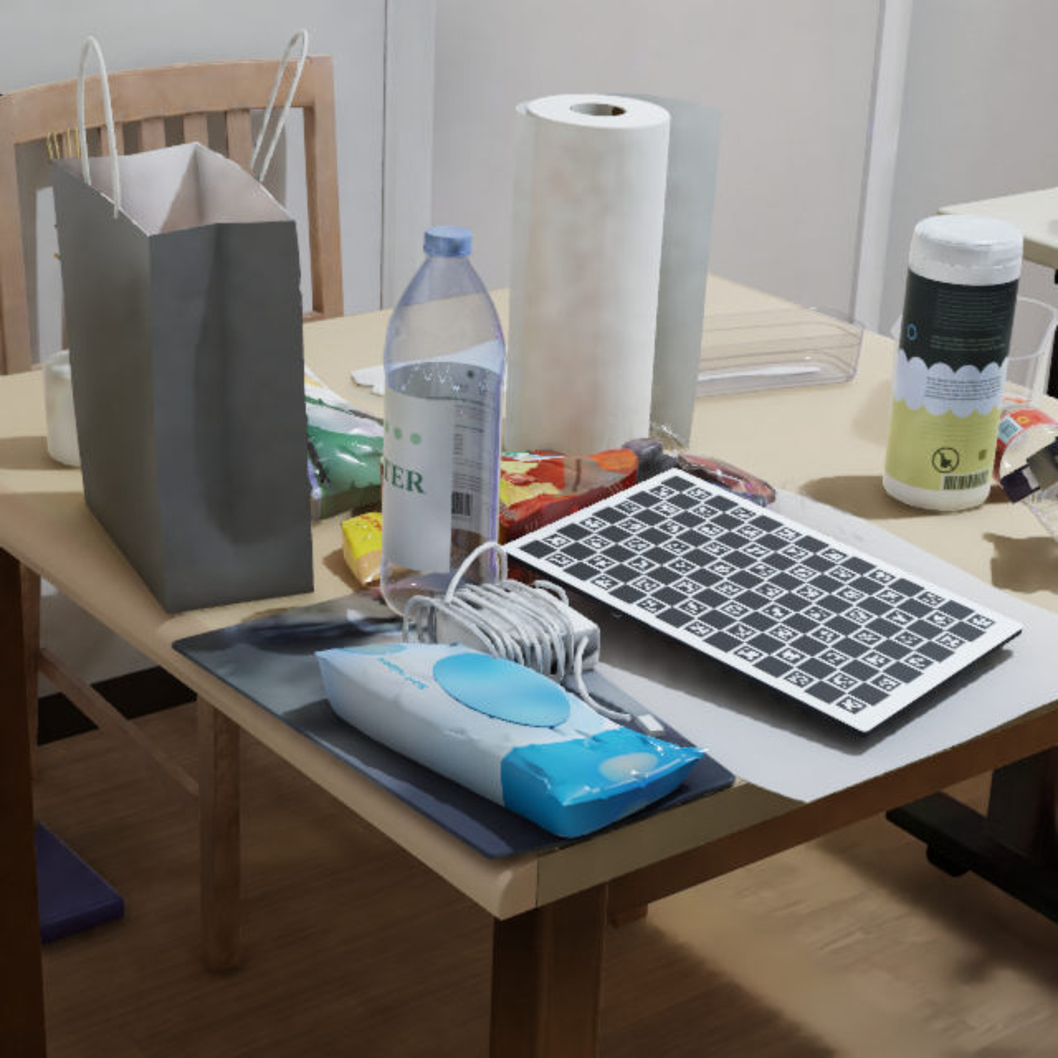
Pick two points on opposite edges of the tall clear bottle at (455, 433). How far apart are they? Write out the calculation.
Actual size ≈ 7.7 cm
Edges: (383, 433), (502, 434)
Apparent size = sqrt((502 - 383)^2 + (434 - 433)^2) = 119 px
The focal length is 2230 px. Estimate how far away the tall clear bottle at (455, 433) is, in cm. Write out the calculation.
Distance from the camera = focal length * actual size / apparent size = 2230 * 7.7 / 119 = 144.3 cm
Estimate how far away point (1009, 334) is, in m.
1.69
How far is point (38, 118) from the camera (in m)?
2.51
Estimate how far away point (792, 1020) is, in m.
2.40
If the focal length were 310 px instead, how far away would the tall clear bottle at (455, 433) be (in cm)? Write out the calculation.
Distance from the camera = focal length * actual size / apparent size = 310 * 7.7 / 119 = 20.1 cm
